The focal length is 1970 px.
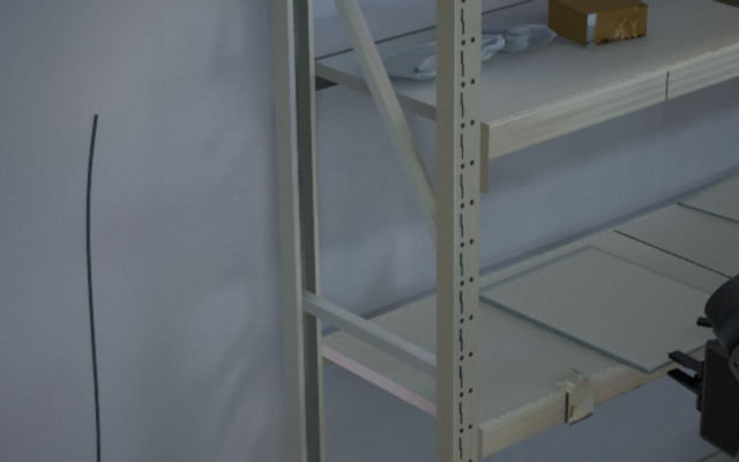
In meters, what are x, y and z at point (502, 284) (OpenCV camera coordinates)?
(0.228, 0.092, 3.375)

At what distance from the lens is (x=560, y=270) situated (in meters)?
3.426

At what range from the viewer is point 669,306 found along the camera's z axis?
3.292 metres

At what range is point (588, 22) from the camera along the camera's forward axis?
3037mm

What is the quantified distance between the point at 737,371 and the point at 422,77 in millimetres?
799

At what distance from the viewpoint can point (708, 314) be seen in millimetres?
2366

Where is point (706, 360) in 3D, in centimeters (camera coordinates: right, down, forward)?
(51.3, 19.8, 300.6)

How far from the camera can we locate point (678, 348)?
124.04 inches

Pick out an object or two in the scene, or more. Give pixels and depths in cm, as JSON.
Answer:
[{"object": "flat panel", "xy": [598, 311], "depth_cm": 327.7}, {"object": "translucent plastic packaging", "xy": [521, 32], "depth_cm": 302.1}, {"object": "shelf clip", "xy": [583, 396], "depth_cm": 305.2}]

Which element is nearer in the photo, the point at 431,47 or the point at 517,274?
the point at 431,47

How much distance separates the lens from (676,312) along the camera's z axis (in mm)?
3271

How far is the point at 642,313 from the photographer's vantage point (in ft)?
10.722

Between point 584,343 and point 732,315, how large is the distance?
0.858m

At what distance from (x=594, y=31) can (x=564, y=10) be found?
6.8 cm

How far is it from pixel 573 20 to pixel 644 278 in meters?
0.546

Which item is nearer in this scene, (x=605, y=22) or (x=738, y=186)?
(x=605, y=22)

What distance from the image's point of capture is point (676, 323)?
323.1cm

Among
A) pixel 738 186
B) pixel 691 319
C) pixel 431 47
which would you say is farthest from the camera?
pixel 738 186
